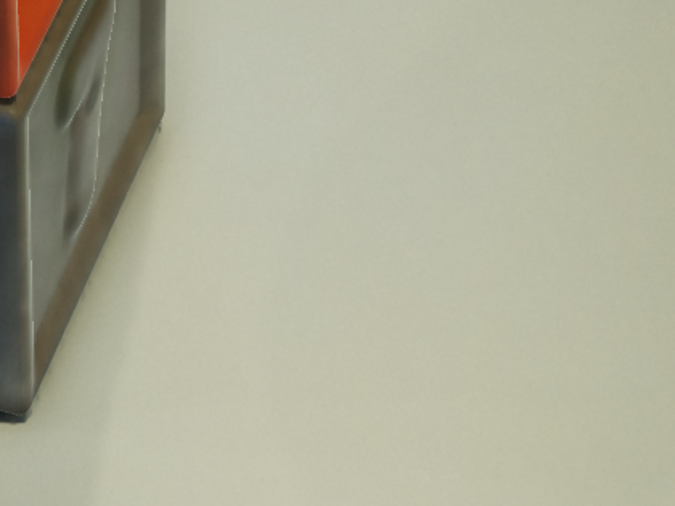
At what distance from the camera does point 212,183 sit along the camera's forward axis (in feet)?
1.925

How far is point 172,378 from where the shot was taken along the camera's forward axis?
22.24 inches

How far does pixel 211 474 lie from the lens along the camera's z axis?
0.555 meters

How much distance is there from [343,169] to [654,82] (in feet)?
0.144

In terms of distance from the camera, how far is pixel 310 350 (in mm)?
569

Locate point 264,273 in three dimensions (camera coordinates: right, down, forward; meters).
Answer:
(-0.009, 0.003, 0.577)

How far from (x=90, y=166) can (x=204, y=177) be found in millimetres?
29

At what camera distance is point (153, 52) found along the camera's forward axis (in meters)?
0.580

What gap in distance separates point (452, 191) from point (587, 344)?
0.098 ft

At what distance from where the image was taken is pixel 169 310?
57.2 cm

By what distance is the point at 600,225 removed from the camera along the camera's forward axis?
584mm

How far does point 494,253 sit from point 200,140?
0.136ft

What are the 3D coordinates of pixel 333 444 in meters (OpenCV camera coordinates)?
(0.000, 0.023, 0.559)

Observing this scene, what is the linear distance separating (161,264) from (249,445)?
0.102ft

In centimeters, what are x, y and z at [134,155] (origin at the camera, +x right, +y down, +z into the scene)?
(-2.6, -1.2, 58.3)

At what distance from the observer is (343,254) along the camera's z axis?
0.579m

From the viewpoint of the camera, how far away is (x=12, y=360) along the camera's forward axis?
0.550 m

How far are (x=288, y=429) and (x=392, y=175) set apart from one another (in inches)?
1.75
